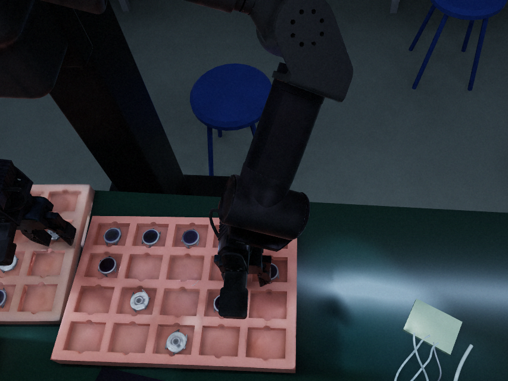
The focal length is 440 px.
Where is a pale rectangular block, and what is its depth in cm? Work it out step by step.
Pixel: (439, 321)
Edge pixels: (425, 342), (441, 311)
Size in pixels = sqrt((441 - 425)^2 + (342 - 311)^2) = 35 px
Actual size: about 7.7 cm
Depth = focal length * actual size / size in pixels = 440 * 7.7 / 35 = 96.8 cm
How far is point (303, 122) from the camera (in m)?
0.603
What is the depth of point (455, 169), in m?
1.977
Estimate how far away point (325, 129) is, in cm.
213.6
